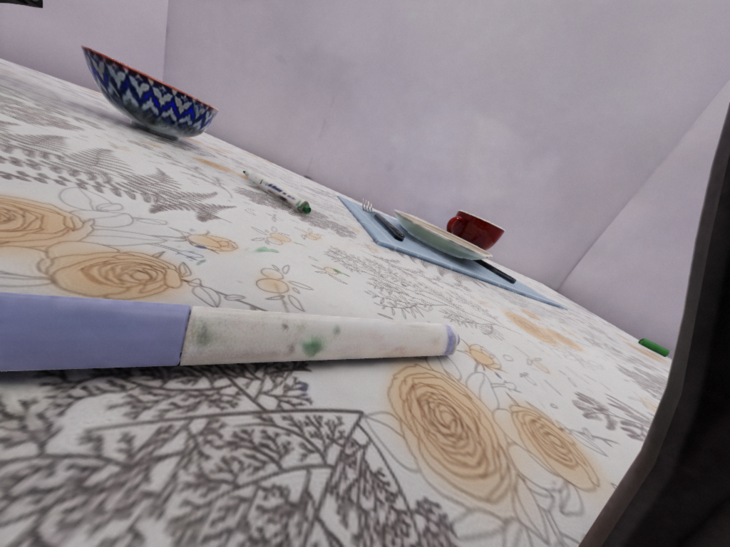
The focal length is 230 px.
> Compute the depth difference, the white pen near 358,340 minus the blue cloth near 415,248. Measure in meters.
-0.225
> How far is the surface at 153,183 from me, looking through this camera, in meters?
0.139
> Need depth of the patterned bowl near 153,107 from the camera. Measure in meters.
0.246
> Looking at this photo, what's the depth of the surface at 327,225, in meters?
0.226
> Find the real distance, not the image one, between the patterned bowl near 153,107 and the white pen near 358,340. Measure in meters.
0.350
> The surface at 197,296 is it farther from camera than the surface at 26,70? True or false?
false
